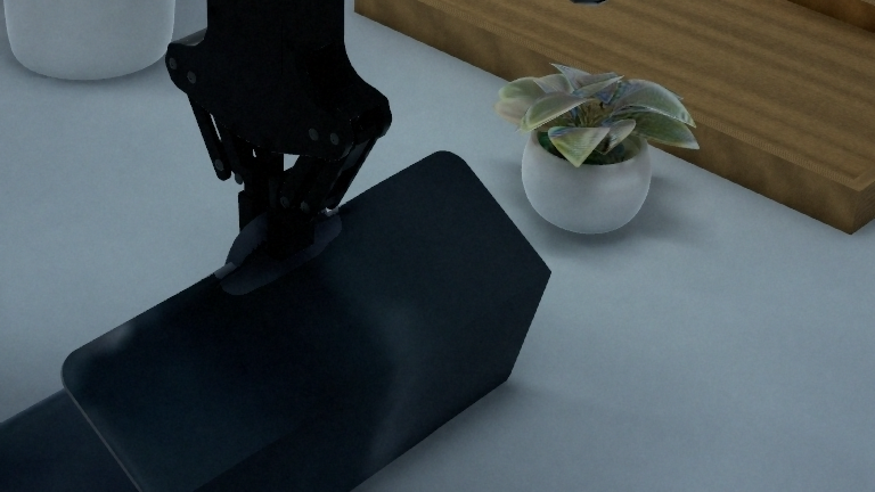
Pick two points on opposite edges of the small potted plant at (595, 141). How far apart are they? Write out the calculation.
Actual size ≈ 8.6 cm
Edge pixels: (521, 173), (682, 104)
Size in pixels = √((682 − 521)² + (173 − 104)²) = 175 px
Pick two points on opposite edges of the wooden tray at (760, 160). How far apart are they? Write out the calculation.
Actual size ≈ 2.6 cm
Edge pixels: (748, 188), (769, 143)
Size in pixels = √((769 − 748)² + (188 − 143)²) = 50 px
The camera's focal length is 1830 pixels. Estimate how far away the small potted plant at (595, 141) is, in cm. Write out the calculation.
Depth = focal length × actual size / size in pixels = 1830 × 8.6 / 175 = 89.9 cm
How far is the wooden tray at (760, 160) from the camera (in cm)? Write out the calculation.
Depth = focal length × actual size / size in pixels = 1830 × 2.6 / 50 = 95.2 cm
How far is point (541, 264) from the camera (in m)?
0.741
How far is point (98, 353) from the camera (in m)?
0.624
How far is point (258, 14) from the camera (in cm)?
62.0
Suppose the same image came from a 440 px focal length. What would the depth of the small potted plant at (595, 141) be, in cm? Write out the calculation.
Depth = focal length × actual size / size in pixels = 440 × 8.6 / 175 = 21.6 cm
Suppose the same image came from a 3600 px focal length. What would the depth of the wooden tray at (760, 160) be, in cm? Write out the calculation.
Depth = focal length × actual size / size in pixels = 3600 × 2.6 / 50 = 187.2 cm
